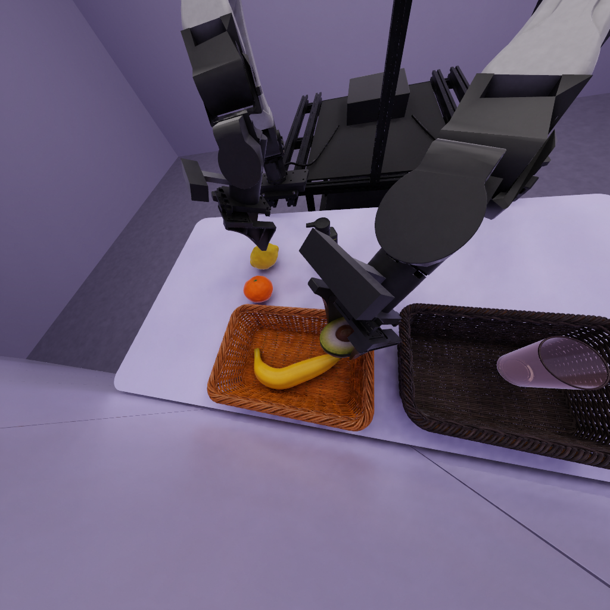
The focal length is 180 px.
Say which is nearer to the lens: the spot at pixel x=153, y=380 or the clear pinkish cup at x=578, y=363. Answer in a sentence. Measured from the camera, the closer of the spot at pixel x=153, y=380 and the clear pinkish cup at x=578, y=363 is the clear pinkish cup at x=578, y=363.
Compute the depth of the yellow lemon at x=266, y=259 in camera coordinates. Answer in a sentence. The depth of the yellow lemon at x=266, y=259 is 19.4 inches.
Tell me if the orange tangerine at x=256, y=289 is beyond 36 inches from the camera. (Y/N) N
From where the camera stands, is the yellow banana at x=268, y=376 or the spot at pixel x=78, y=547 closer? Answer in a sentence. Between the yellow banana at x=268, y=376 and the spot at pixel x=78, y=547, the lens is nearest to the spot at pixel x=78, y=547.
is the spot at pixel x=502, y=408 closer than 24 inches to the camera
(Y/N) Y
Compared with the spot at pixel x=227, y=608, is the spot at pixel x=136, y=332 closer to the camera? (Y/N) N
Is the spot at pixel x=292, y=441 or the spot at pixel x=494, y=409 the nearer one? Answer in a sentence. In this photo, of the spot at pixel x=292, y=441 and the spot at pixel x=494, y=409, the one closer to the camera is the spot at pixel x=292, y=441.
